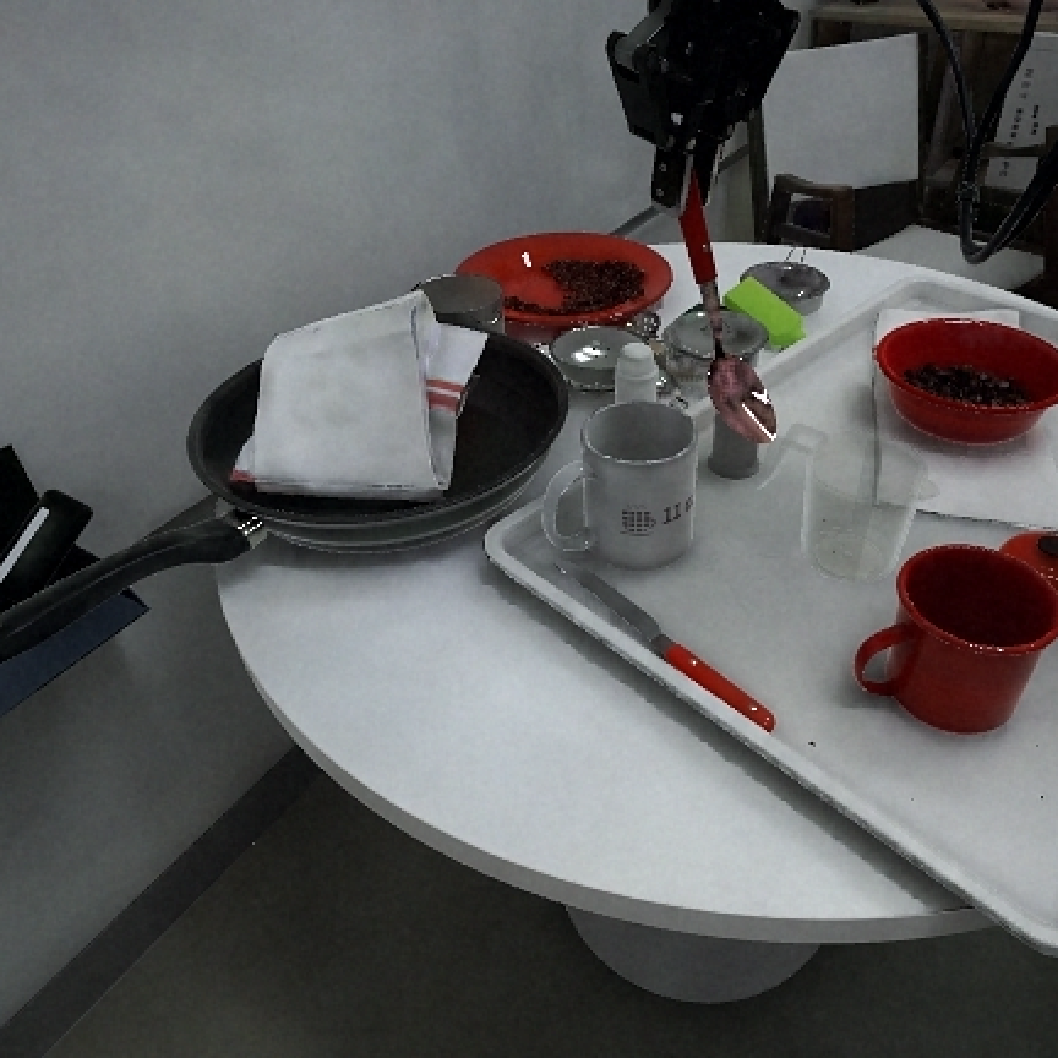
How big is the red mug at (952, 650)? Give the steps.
Real size ≈ 11.4 cm
Edges: (914, 717), (1007, 554)
Size in the image = √((1007 - 914)² + (717 - 554)²) = 188 px
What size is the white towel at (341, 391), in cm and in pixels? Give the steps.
Real size ≈ 17.0 cm
Edges: (262, 371), (455, 420)
Size in the image = √((455 - 262)² + (420 - 371)²) = 199 px
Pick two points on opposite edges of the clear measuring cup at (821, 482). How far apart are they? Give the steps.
Real size ≈ 11.6 cm
Edges: (766, 448), (906, 535)
Size in the image = √((906 - 766)² + (535 - 448)²) = 165 px
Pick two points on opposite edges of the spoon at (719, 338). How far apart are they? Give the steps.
Real size ≈ 14.2 cm
Edges: (679, 215), (754, 442)
Size in the image = √((754 - 679)² + (442 - 215)²) = 239 px
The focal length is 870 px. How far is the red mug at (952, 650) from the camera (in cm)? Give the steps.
Distance from the camera = focal length × real size / size in the image = 870 × 11.4 / 188 = 52.8 cm
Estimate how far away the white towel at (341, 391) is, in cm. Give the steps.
Distance from the camera = focal length × real size / size in the image = 870 × 17.0 / 199 = 74.3 cm
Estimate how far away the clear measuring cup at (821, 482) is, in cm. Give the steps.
Distance from the camera = focal length × real size / size in the image = 870 × 11.6 / 165 = 61.2 cm
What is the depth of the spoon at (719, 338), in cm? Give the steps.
Distance from the camera = focal length × real size / size in the image = 870 × 14.2 / 239 = 51.7 cm
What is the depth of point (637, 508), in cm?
60.8
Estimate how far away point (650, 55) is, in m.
0.405
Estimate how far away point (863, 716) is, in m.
0.539
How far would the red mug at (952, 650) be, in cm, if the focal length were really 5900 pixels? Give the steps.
Distance from the camera = focal length × real size / size in the image = 5900 × 11.4 / 188 = 357.8 cm
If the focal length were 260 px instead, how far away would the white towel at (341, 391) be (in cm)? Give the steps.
Distance from the camera = focal length × real size / size in the image = 260 × 17.0 / 199 = 22.2 cm
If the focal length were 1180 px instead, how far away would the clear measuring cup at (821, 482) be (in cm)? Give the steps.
Distance from the camera = focal length × real size / size in the image = 1180 × 11.6 / 165 = 83.0 cm
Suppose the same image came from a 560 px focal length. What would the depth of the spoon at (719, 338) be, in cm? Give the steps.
Distance from the camera = focal length × real size / size in the image = 560 × 14.2 / 239 = 33.3 cm
